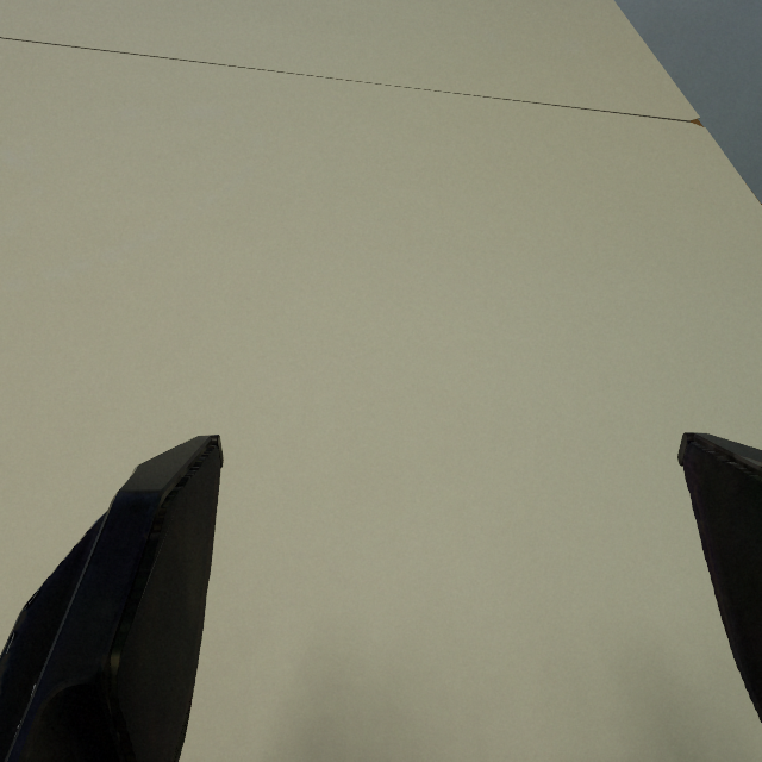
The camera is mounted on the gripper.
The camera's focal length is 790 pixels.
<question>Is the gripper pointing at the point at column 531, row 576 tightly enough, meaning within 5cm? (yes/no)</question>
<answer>No.</answer>
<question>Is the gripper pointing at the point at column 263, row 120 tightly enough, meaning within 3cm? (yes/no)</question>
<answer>No.</answer>
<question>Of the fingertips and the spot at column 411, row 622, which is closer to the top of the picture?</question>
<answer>The fingertips.</answer>
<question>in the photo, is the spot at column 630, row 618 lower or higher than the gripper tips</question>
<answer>Lower.</answer>
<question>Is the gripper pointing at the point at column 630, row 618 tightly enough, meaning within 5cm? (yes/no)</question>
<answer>No.</answer>
